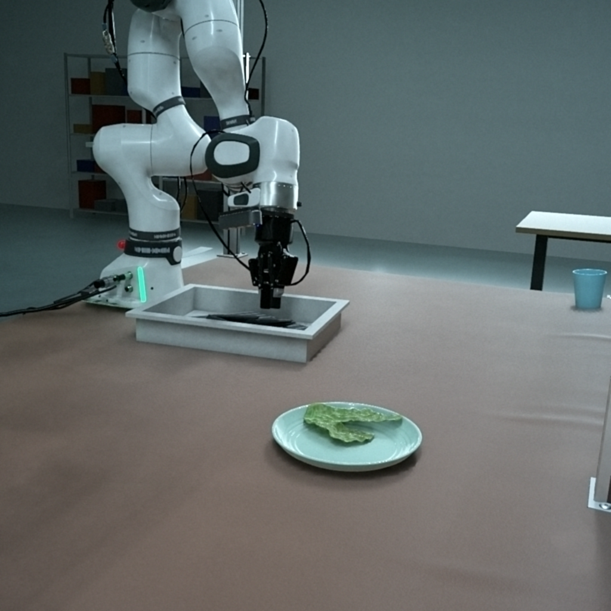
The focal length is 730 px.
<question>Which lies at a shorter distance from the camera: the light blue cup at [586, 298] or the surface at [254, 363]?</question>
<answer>surface at [254, 363]</answer>
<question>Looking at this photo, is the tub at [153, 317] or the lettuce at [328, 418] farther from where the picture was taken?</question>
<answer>tub</answer>
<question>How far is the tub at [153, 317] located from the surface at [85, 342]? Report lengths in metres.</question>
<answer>0.14</answer>
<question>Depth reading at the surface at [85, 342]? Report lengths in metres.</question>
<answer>1.40</answer>
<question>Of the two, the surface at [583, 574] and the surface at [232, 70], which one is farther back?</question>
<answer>surface at [232, 70]</answer>
